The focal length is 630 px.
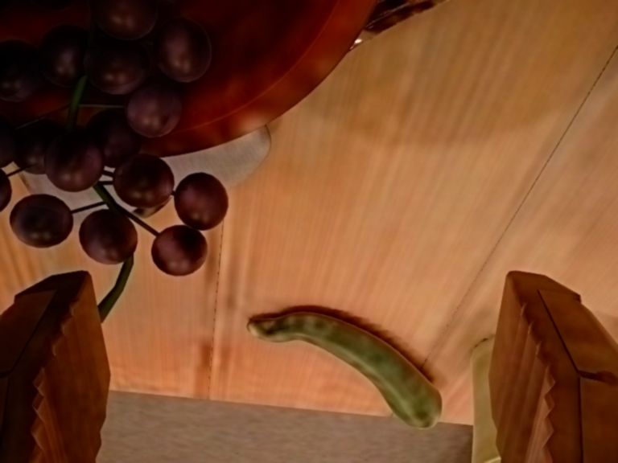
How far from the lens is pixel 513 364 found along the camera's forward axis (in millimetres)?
111

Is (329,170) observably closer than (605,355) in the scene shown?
No

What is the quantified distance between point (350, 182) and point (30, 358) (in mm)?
231

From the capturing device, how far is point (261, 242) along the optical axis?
34.7 centimetres

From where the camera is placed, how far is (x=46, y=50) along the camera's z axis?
17.0 centimetres

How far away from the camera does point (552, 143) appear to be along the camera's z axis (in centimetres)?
28.7

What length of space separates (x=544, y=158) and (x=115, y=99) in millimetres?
195

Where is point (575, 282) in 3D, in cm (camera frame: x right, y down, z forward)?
(15.4, 3.0, 36.6)

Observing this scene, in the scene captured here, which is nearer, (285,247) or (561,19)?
(561,19)

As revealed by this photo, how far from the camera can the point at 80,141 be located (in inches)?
6.83

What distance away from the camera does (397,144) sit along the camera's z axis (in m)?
0.290

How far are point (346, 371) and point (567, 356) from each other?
1.221ft

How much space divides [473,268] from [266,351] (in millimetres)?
158

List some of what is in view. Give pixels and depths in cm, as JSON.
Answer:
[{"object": "dark purple grapes", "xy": [184, 62], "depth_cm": 17.1}, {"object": "green curved vegetable", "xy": [317, 330], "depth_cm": 38.6}]

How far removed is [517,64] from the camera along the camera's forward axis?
0.840 ft

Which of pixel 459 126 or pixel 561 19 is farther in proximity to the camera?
pixel 459 126

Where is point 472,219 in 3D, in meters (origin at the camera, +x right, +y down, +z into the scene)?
(0.085, -0.006, 0.328)

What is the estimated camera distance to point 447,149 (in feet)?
0.958
